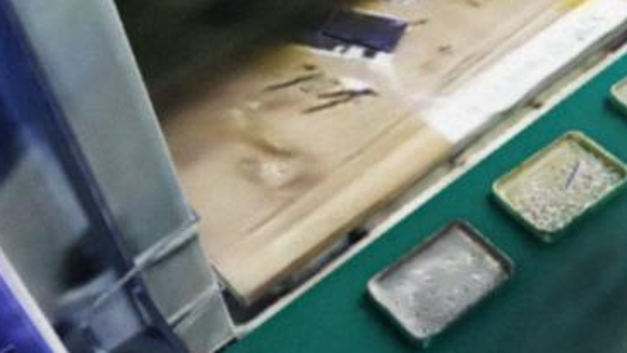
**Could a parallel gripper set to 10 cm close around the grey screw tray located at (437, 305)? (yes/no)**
Yes

